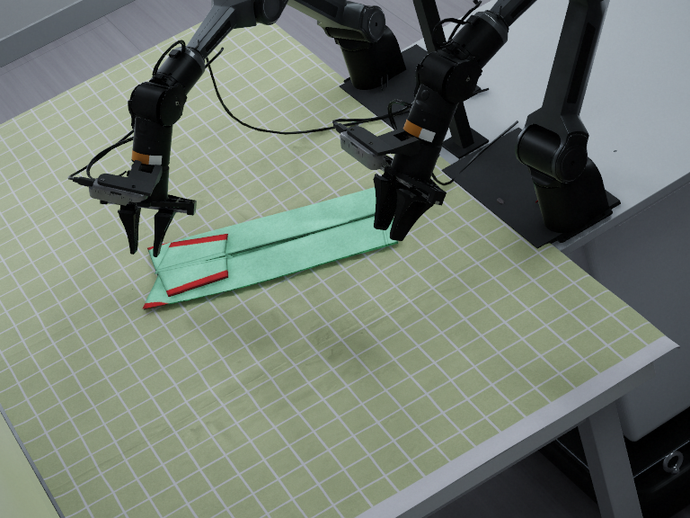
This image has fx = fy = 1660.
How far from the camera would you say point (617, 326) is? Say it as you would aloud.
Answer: two hundred twenty-five centimetres
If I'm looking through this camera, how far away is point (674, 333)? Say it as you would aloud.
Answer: two hundred eighty-two centimetres
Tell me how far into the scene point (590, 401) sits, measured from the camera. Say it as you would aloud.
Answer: two hundred sixteen centimetres
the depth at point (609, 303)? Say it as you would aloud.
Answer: two hundred twenty-nine centimetres
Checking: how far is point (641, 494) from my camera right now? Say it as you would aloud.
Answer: two hundred eighty-seven centimetres
